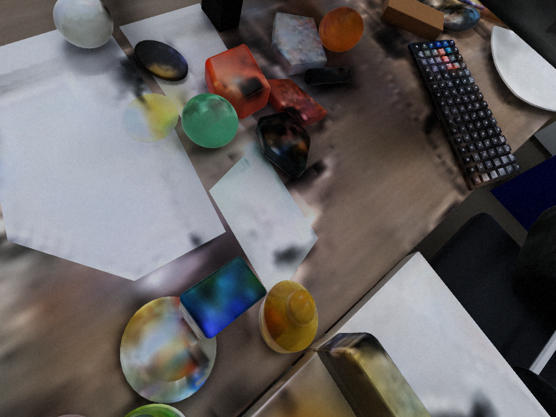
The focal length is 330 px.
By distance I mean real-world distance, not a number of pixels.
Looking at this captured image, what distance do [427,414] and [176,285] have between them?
281 millimetres

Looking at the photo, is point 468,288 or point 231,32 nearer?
point 231,32

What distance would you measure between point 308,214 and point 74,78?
0.364 meters

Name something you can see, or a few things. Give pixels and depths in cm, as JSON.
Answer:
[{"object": "yellow bottle", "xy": [291, 316], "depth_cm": 31.0}, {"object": "orange-red toy block", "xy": [234, 77], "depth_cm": 46.5}, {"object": "keyboard", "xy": [494, 156], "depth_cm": 58.2}, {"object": "green ball", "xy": [212, 130], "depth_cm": 40.8}]

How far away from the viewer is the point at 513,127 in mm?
638

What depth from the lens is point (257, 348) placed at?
1.238 feet

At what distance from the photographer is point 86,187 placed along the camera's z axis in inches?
15.59

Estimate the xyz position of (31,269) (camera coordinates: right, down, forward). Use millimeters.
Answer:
(-260, 64, 351)

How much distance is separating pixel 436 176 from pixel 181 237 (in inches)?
16.13

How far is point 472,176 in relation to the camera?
55.0 centimetres

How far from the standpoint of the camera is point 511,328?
2.460 feet

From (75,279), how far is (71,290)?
0.44 inches

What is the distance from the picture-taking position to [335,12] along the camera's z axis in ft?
1.765

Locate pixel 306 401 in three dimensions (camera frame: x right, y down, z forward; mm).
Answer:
(29, 202, 350)

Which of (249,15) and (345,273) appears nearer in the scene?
(345,273)

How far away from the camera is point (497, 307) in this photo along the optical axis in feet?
2.498

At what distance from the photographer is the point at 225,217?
0.426 meters

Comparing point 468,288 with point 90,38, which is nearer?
point 90,38
